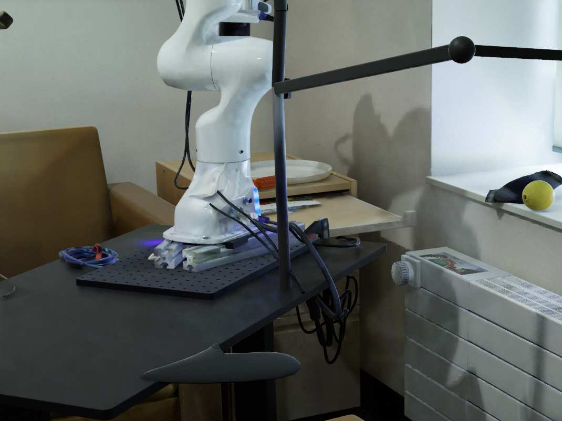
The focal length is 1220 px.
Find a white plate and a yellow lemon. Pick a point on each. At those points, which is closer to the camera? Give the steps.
White plate: at (320, 170), depth ~ 338.9 cm
Yellow lemon: at (537, 192), depth ~ 266.8 cm
Compare the depths: 266.8 < 338.9
Closer to the camera: yellow lemon
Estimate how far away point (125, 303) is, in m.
2.189
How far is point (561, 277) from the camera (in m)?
2.645
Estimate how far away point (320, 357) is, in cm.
332.7
